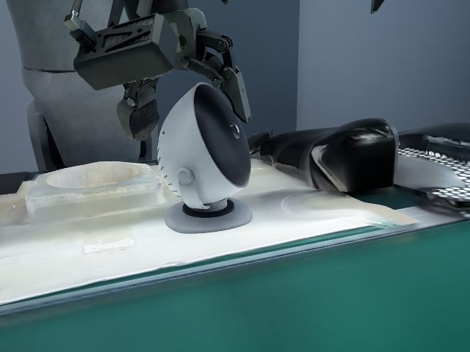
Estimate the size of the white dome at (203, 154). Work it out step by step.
True size ~ 14.4 cm
Edge pixels: (196, 85), (212, 232)
Size in the image = sqrt((212 - 196)**2 + (232 - 85)**2) = 148 px
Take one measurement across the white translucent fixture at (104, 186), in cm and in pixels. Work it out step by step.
True size ~ 14.7 cm
Edge pixels: (25, 198), (158, 178)
Size in the image = sqrt((158 - 25)**2 + (198 - 178)**2) = 134 px
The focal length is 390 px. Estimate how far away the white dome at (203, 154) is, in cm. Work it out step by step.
Distance = focal length * true size / size in the image = 390 * 14.4 / 148 = 37.9 cm
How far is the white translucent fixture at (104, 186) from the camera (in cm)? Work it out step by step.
Distance = focal length * true size / size in the image = 390 * 14.7 / 134 = 42.8 cm
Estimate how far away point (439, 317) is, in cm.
26.0
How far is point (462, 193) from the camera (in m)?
0.461
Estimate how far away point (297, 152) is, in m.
0.565
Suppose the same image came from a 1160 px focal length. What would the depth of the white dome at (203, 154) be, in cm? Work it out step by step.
Distance = focal length * true size / size in the image = 1160 * 14.4 / 148 = 112.9 cm
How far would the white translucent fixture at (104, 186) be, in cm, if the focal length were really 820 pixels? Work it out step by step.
Distance = focal length * true size / size in the image = 820 * 14.7 / 134 = 90.0 cm
